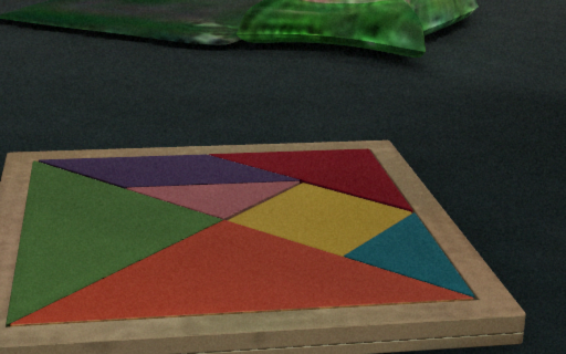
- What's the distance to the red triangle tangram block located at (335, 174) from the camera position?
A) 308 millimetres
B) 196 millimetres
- A) 308 millimetres
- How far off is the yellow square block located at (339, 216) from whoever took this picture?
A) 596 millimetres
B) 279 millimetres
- B) 279 millimetres
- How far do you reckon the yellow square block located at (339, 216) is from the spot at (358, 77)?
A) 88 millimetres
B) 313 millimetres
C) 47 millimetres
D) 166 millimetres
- D) 166 millimetres
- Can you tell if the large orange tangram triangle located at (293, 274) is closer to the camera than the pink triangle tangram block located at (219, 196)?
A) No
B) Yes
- B) Yes
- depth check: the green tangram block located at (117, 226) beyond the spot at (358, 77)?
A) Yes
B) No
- B) No
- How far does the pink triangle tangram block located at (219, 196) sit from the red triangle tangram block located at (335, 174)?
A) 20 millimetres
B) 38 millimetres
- B) 38 millimetres
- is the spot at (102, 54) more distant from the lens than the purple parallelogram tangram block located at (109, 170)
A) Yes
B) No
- A) Yes
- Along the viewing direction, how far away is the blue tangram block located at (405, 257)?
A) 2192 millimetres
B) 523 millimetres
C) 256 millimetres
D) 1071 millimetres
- C) 256 millimetres
